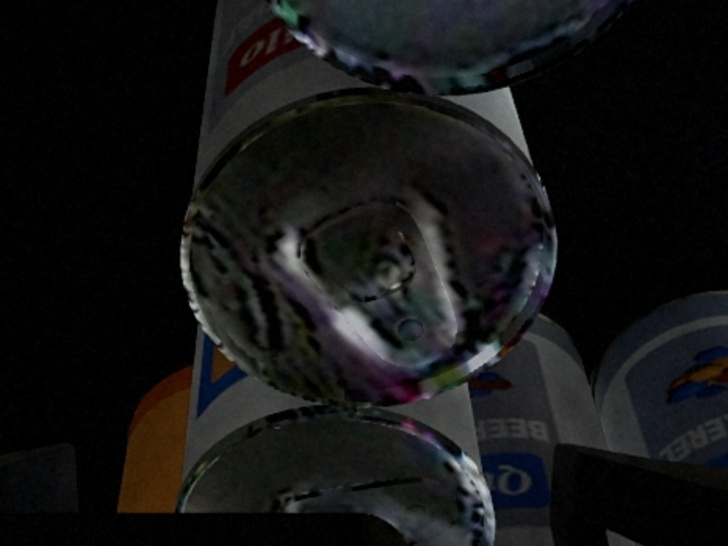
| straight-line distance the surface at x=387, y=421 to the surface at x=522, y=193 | 4.3cm |
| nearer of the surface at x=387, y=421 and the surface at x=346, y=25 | the surface at x=346, y=25 |
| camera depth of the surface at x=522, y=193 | 18.3cm |
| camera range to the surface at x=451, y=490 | 21.4cm |
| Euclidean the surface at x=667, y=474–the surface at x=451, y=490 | 6.1cm |
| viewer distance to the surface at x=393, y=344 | 19.5cm |
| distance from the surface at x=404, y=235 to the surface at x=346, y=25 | 3.2cm |
